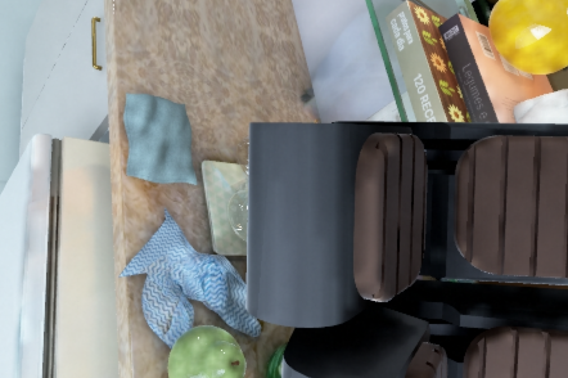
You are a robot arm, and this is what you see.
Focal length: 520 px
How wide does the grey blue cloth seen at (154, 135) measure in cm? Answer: It's about 10 centimeters across.
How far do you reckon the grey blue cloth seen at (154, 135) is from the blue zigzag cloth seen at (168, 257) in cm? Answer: approx 18 centimeters
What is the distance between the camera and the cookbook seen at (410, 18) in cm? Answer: Roughly 55 centimeters.
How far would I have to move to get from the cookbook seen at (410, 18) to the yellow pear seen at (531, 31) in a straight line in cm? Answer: 12 centimeters or so.
